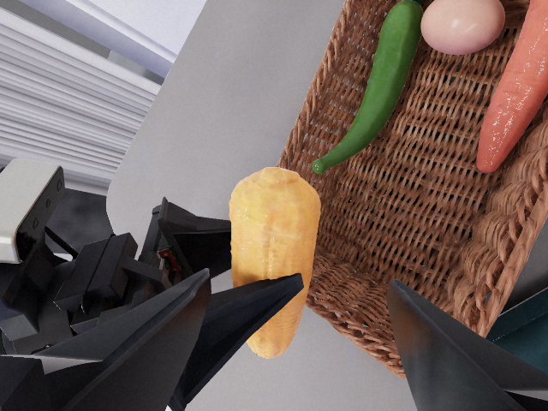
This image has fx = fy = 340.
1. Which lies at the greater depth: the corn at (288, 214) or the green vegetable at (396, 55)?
the green vegetable
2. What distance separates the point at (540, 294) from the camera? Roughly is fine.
about 0.21 metres
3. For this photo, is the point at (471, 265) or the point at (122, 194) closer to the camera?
the point at (471, 265)
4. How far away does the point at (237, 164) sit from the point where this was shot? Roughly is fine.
about 0.45 metres
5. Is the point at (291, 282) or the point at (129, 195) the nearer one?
the point at (291, 282)
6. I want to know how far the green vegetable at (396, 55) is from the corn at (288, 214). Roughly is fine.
about 0.19 metres
